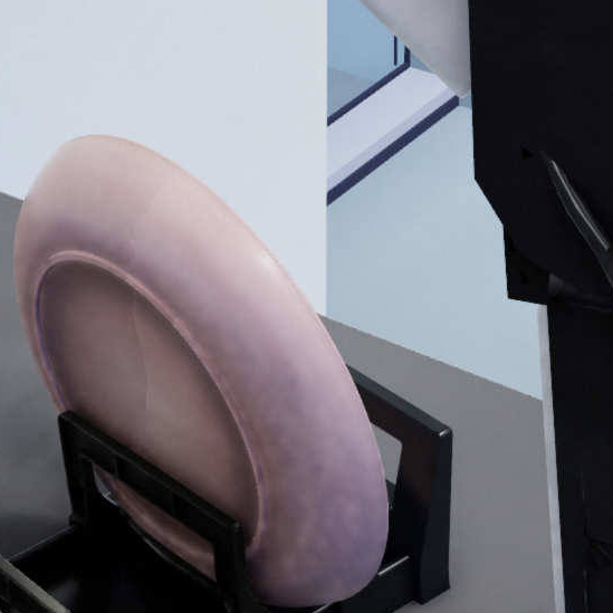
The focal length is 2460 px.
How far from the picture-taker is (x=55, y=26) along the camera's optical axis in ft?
5.268

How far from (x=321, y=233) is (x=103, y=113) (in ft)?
1.162

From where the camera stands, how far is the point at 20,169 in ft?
5.319

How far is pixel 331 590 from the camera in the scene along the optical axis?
0.885 m

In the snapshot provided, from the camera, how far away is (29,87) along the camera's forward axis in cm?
160.2

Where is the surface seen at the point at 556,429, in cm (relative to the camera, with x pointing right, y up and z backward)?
(5.3, -2.6, -52.1)

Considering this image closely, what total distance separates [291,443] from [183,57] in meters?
0.944

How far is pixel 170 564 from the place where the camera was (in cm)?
96.3

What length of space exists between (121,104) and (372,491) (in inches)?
35.04

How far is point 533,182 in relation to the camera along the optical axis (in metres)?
0.473

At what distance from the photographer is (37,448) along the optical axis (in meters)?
1.051

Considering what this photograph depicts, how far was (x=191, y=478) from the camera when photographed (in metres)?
0.895

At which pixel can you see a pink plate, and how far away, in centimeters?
(143, 236), 83.9 centimeters

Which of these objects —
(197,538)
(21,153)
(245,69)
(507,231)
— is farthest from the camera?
(245,69)

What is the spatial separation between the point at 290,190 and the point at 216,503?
1.054 metres

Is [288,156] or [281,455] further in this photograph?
[288,156]

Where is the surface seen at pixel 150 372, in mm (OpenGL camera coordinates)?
(-56, -24, -877)

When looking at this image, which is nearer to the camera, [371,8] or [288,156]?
[371,8]
